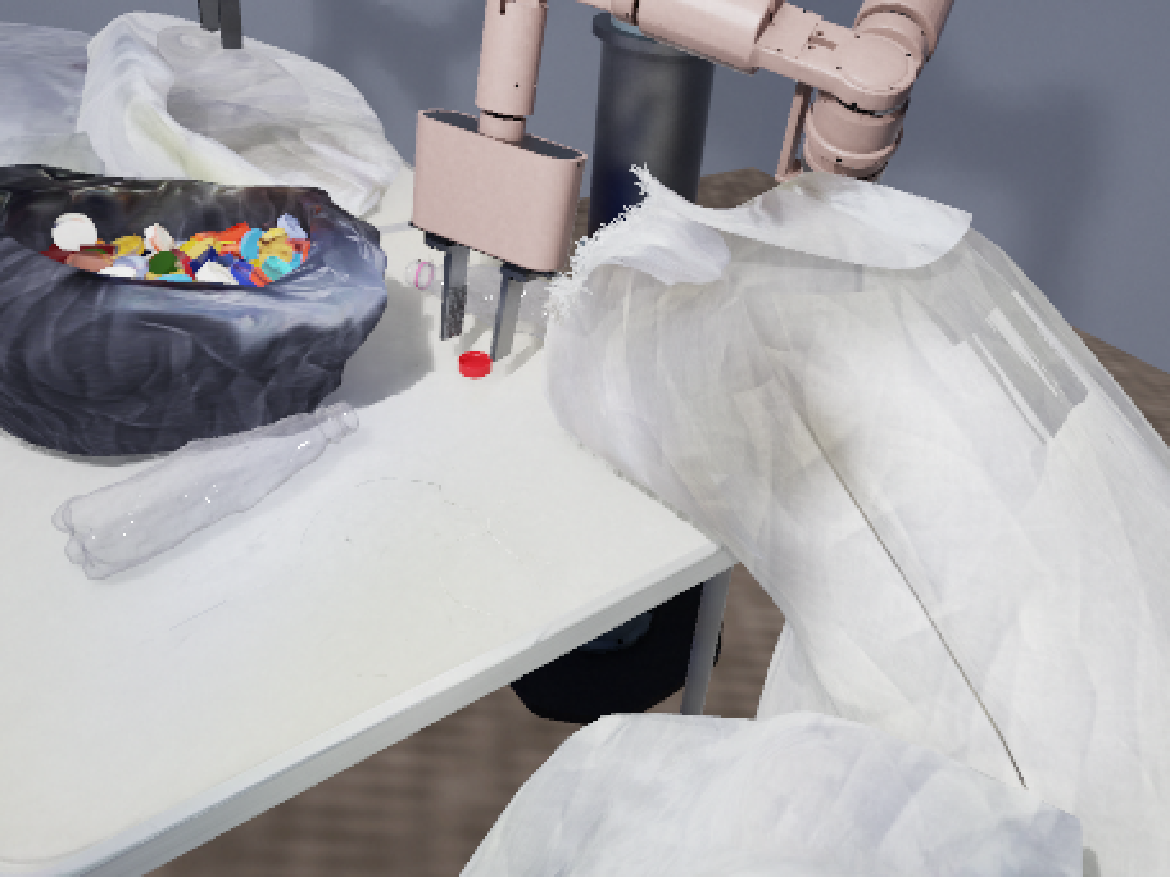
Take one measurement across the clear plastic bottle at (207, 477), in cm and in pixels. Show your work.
Actual size ≈ 5.7 cm
Edges: (190, 441), (225, 516)
Size in pixels = √((225 − 190)² + (516 − 441)²) = 83 px
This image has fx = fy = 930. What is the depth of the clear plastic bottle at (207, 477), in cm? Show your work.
Distance = focal length × actual size ÷ size in pixels = 930 × 5.7 ÷ 83 = 63.9 cm
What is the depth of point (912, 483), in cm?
54.4
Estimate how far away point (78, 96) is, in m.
1.119
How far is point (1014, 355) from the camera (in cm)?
58.9
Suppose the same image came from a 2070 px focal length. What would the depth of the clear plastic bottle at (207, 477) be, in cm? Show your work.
Distance = focal length × actual size ÷ size in pixels = 2070 × 5.7 ÷ 83 = 142.2 cm
